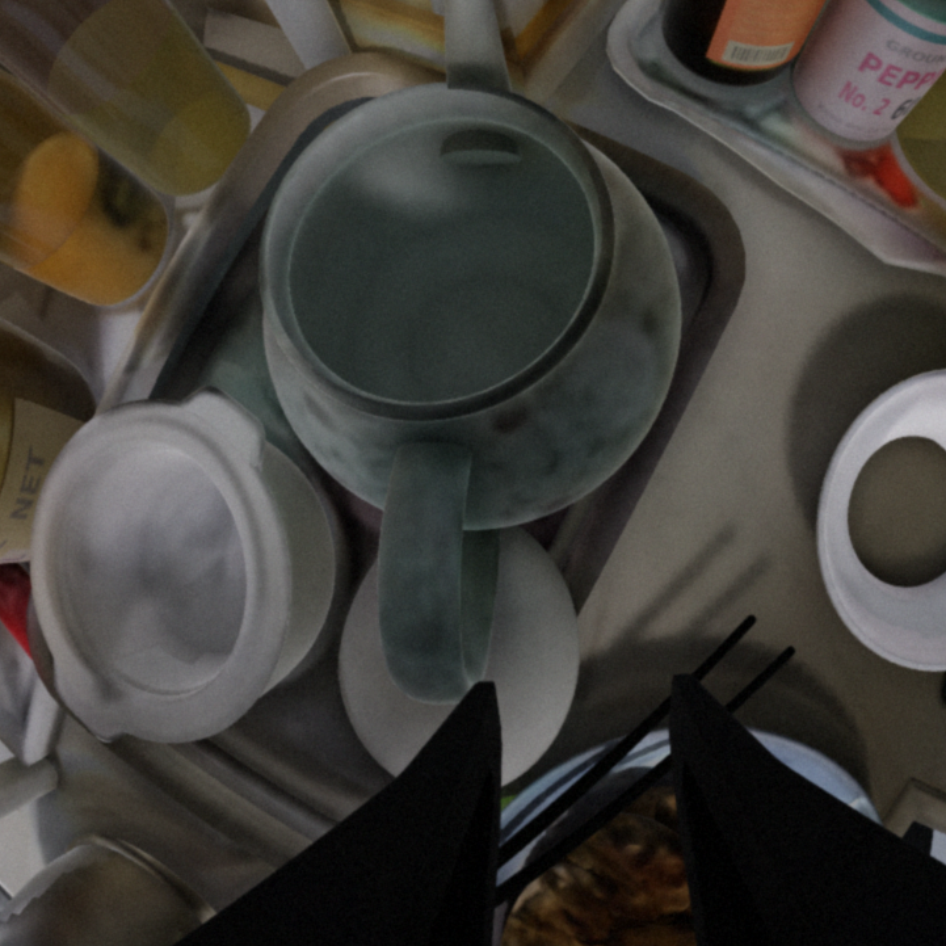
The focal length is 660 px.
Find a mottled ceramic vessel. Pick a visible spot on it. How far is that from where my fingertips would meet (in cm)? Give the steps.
Where the fingertips would meet: at (584, 705), depth ≈ 10.8 cm
Mottled ceramic vessel: at (434, 337), depth ≈ 25.7 cm
Ahead = object depth - fingertip depth = 25.7 - 10.8 = 14.9 cm
Right of the fingertips ≈ -5.6 cm
Down from the fingertips ≈ -9.0 cm
Straight-line distance = √(ahead² + right² + down²) = √(14.9² + (-5.6)² + (-9.0)²) = 18.3 cm
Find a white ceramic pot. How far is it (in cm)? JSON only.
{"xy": [171, 596], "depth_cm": 24.1}
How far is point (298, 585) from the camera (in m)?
0.200
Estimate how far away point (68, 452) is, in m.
0.190
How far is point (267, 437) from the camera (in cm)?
25.8
